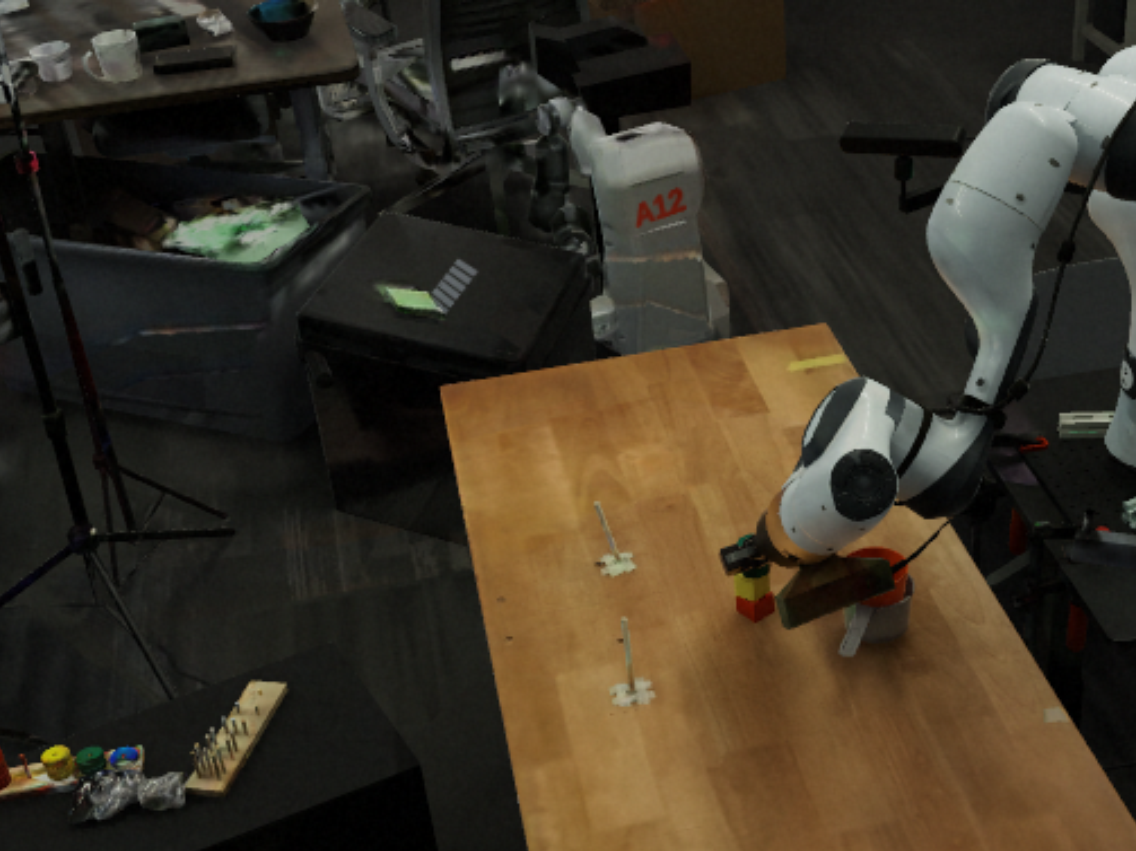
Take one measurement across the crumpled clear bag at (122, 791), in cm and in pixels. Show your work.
True span ≈ 14.2 cm
Endpoints: (72, 799), (186, 782)
Span in pixels = √((186 - 72)² + (799 - 782)²) = 115 px
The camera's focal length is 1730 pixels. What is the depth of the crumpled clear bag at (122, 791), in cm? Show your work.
Depth = focal length · true span / span in pixels = 1730 · 14.2 / 115 = 213.6 cm
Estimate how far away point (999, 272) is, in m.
1.731
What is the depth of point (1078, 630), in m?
2.230
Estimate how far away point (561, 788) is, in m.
1.845
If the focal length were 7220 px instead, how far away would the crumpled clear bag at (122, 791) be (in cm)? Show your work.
Depth = focal length · true span / span in pixels = 7220 · 14.2 / 115 = 891.5 cm
